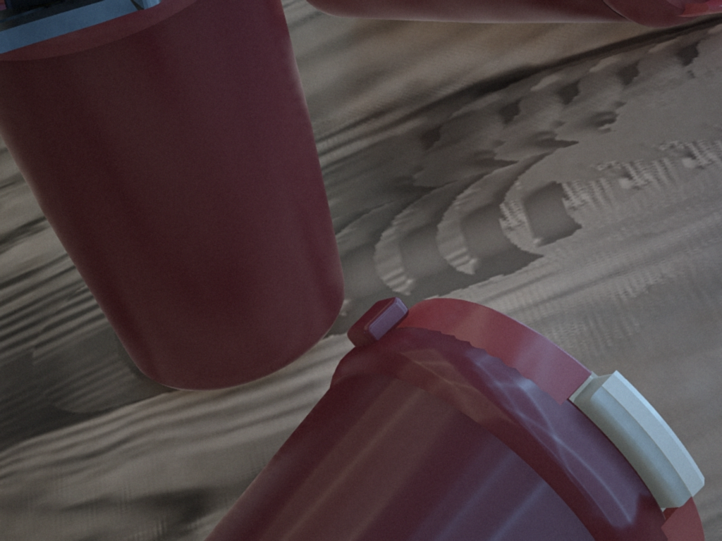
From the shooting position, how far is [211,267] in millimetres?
711

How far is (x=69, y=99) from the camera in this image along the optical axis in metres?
0.678

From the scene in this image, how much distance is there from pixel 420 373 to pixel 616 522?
49 mm

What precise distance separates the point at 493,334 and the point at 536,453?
2.9cm

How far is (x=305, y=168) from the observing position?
721mm

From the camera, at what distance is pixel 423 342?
0.572 meters

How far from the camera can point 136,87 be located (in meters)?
0.676

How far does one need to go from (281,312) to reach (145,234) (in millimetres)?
46

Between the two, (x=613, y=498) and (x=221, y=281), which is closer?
(x=613, y=498)

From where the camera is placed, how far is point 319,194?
731 millimetres

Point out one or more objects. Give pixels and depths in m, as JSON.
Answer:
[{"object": "red cup", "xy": [242, 287], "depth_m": 0.717}]

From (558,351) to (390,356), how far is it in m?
0.034

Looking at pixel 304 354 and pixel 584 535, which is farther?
pixel 304 354

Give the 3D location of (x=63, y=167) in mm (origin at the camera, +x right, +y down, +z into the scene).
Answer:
(-73, -25, 695)

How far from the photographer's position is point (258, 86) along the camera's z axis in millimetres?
696

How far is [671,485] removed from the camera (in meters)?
0.561

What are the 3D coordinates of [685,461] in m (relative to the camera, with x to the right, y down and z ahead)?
(0.064, 0.038, 0.562)

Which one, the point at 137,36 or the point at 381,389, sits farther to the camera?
the point at 137,36
